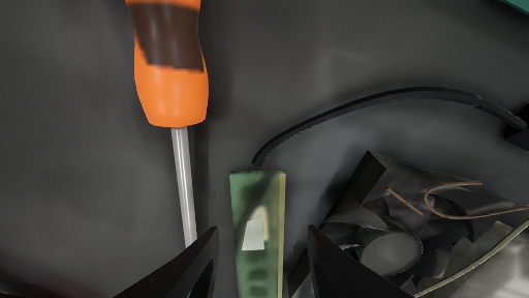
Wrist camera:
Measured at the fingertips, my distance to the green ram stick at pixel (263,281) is 2.2in.
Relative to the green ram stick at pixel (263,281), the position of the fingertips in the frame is higher.
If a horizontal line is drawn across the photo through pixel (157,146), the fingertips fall below it.
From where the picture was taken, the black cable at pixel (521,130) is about 4.3in away.
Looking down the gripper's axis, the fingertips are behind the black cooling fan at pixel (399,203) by 0.3in.
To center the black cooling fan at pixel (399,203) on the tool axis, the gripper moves 2.8in right and 0.5in up.
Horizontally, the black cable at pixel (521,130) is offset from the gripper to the right.
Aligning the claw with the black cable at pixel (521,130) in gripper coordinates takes 5.0in right and 2.0in up.
